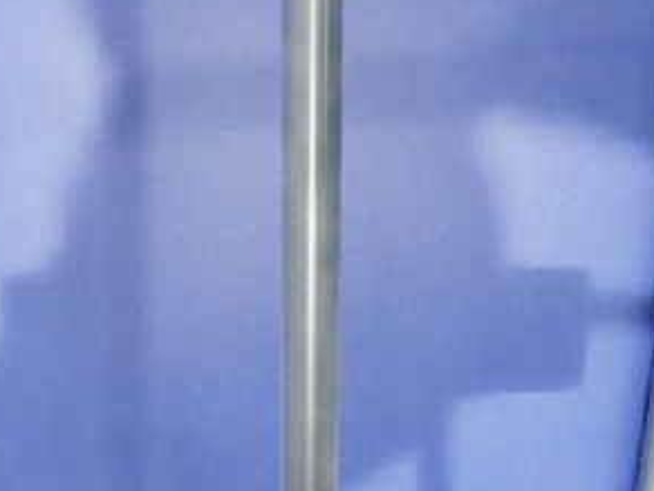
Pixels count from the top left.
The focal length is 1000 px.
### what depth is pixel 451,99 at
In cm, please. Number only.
22.7

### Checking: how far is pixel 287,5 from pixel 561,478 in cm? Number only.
16.0

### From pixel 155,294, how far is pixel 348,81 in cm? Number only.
6.6

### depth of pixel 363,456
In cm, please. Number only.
24.5

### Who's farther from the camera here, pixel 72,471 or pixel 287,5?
pixel 72,471

